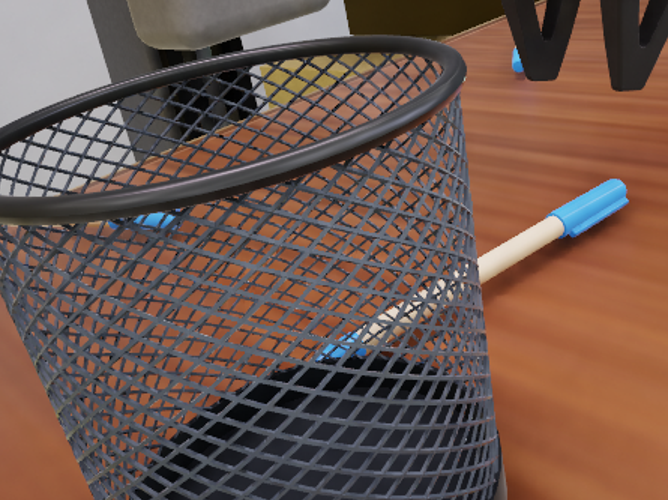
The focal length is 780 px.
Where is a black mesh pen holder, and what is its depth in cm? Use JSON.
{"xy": [439, 419], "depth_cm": 19.2}
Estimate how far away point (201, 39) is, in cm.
61.9
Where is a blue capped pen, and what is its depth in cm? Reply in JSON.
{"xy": [605, 197], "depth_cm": 28.6}
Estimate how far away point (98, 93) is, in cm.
17.1
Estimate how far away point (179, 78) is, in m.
0.182
